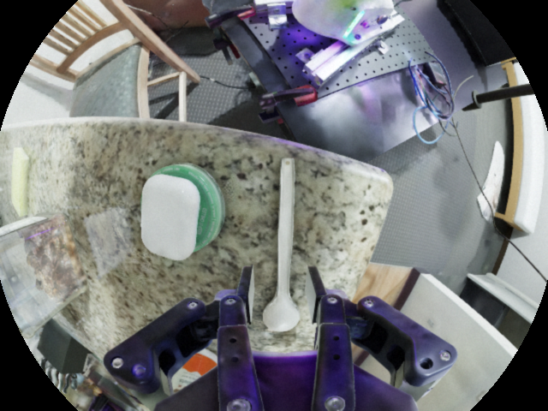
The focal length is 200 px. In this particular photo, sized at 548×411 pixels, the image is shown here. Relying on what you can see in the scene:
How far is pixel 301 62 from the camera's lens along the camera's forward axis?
307 mm

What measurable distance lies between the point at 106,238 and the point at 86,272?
94mm

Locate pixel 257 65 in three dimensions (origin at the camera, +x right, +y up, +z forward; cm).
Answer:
(-3.4, 28.5, 32.6)

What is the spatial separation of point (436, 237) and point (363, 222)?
1.643 metres

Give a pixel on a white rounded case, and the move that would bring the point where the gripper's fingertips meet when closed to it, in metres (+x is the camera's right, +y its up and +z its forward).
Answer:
(176, 199), offset (-0.065, 0.055, -0.021)

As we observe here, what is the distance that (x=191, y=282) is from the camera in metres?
0.166

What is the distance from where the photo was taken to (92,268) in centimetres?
16.7

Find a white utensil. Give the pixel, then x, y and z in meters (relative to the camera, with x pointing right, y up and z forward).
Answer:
(286, 312), at (0.011, -0.096, 0.157)

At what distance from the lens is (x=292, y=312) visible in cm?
16.0

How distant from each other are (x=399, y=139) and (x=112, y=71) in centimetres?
89.0

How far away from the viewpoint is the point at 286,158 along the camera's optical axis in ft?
0.468

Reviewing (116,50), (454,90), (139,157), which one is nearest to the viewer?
(139,157)

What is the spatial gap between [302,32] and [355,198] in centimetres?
39.1

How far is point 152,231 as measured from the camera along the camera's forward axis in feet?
0.383

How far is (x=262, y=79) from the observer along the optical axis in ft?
1.093

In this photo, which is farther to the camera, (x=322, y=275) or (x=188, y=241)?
(x=322, y=275)

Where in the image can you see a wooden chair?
[115,96]

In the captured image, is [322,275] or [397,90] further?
[397,90]

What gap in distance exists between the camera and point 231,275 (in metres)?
0.164

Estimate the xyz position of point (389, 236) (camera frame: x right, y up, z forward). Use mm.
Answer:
(799, -217, 1184)
